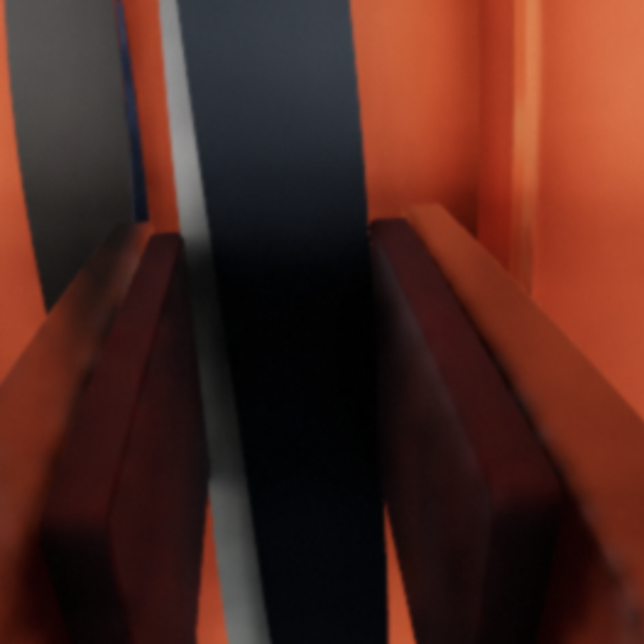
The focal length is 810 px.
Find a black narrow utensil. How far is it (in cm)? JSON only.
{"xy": [297, 363], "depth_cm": 7.0}
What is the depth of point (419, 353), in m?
0.048
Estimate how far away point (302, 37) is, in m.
0.056
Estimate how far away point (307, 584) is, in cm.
8.2
